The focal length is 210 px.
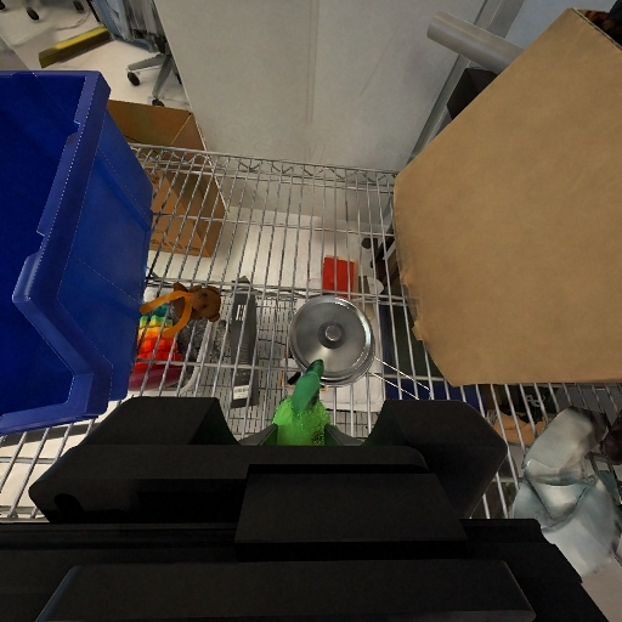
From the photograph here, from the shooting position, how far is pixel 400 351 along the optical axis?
0.667 m

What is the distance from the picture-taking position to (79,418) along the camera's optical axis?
164mm

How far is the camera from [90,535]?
0.099 ft

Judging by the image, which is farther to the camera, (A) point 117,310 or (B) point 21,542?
(A) point 117,310

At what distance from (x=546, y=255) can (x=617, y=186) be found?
0.058 metres

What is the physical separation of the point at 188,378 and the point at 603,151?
0.957m

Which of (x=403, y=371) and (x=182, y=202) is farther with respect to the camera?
(x=182, y=202)

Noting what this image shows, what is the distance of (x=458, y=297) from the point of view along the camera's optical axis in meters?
0.259

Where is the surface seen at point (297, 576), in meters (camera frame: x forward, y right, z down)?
(0.023, -0.001, 0.028)

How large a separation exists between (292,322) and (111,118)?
0.330 meters

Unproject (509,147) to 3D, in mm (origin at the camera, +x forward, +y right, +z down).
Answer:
(235, 218, -179)

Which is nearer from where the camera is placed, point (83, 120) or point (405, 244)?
point (83, 120)

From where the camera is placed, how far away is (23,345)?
0.746ft

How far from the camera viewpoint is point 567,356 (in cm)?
17.6

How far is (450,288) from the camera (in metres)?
0.268

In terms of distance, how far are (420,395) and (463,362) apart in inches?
18.08

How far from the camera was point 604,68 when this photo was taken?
17.7 centimetres
